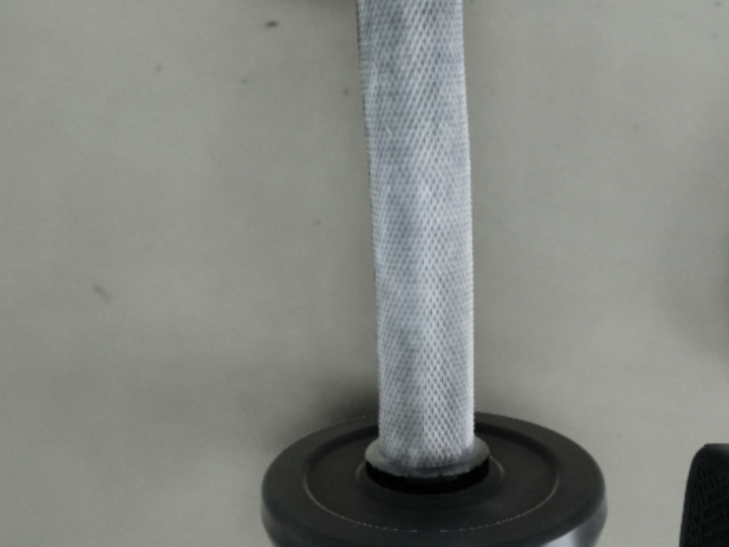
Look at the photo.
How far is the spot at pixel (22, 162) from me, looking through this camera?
It's 0.252 metres away.
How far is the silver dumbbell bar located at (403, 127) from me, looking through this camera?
It's 0.208 metres away.
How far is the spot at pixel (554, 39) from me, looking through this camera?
It's 0.270 metres away.
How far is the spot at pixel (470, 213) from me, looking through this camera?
It's 0.221 metres away.
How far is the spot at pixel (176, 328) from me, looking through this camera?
It's 0.267 metres away.
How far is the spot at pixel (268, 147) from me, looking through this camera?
It's 0.262 metres away.
